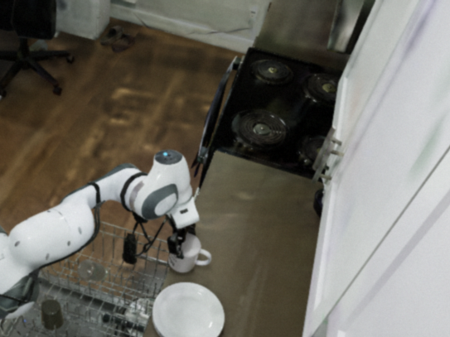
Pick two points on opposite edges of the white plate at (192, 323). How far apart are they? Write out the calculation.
Actual span ≈ 20.3 cm
Opposite edges: (152, 315), (224, 315)
Apparent span = 224 - 152 = 72 px
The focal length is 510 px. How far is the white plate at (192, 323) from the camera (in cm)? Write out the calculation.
Depth = focal length * actual span / apparent span = 510 * 20.3 / 72 = 143.8 cm
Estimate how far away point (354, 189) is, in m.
0.975
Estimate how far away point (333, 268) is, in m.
0.938
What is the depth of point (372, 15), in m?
1.302
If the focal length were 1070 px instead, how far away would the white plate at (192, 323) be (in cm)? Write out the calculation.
Depth = focal length * actual span / apparent span = 1070 * 20.3 / 72 = 301.7 cm
